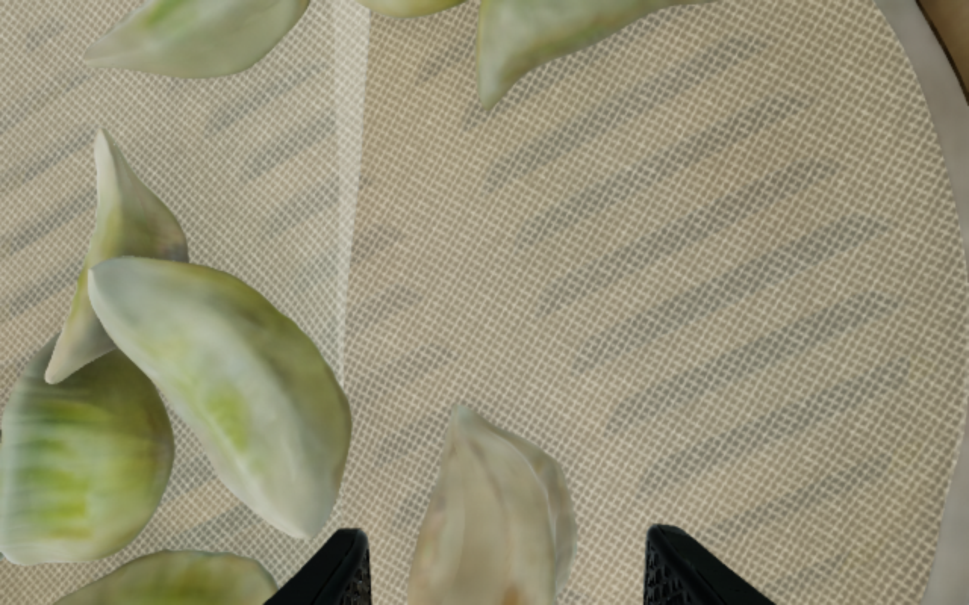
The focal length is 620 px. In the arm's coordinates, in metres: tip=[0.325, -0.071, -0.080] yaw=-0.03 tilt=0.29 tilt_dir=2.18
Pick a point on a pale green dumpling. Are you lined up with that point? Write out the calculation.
Pale green dumpling: pixel (182, 319)
Going straight down, the gripper lands at: (509, 553)
Error right in the image ≈ -0.056 m
Error up in the image ≈ 0.046 m
Image right, in the arm's axes = (cos(yaw), sin(yaw)) = (cos(-0.03), sin(-0.03)) = (1.000, -0.030)
Image up, in the arm's axes = (-sin(yaw), cos(yaw)) = (0.030, 1.000)
Move = error right * image right + error up * image up = -0.056 * (1.000, -0.030) + 0.046 * (0.030, 1.000) = (-0.055, 0.048) m
Target = tip + move = (0.325, -0.071) + (-0.055, 0.048) = (0.270, -0.023) m
Length of the move = sqrt((-0.055)^2 + 0.048^2) = 0.073 m
Lined up (within 0.02 m)? 0.073 >= 0.02, so no
